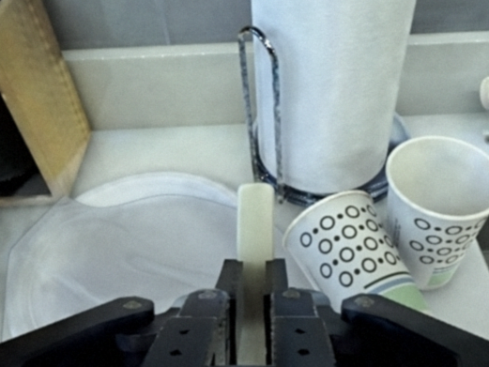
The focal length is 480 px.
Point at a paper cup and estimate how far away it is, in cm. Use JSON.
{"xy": [426, 186], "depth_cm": 43.7}
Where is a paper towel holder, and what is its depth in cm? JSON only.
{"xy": [266, 176], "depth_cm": 50.0}
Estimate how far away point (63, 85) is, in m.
0.52
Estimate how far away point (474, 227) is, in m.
0.36
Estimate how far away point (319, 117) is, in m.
0.40
